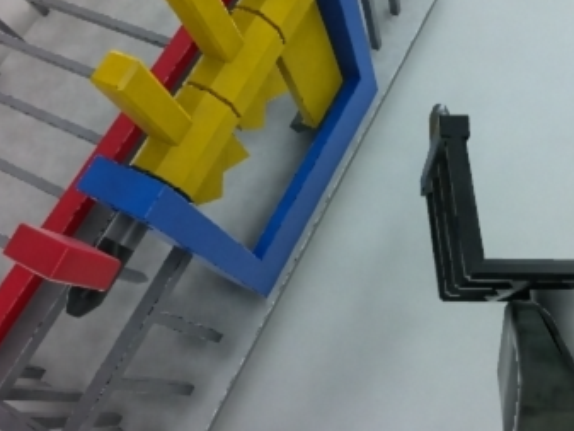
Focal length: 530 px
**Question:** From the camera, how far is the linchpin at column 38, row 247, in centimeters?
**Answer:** around 12.4 centimeters

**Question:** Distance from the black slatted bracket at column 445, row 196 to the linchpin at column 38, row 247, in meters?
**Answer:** around 0.087 meters

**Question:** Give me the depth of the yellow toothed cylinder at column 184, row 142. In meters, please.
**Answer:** around 0.144 meters

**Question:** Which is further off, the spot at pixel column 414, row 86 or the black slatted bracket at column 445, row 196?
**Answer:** the spot at pixel column 414, row 86

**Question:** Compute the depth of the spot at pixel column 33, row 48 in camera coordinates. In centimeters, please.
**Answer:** around 21.0 centimeters

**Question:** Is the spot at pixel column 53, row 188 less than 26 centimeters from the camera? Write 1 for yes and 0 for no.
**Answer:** 1

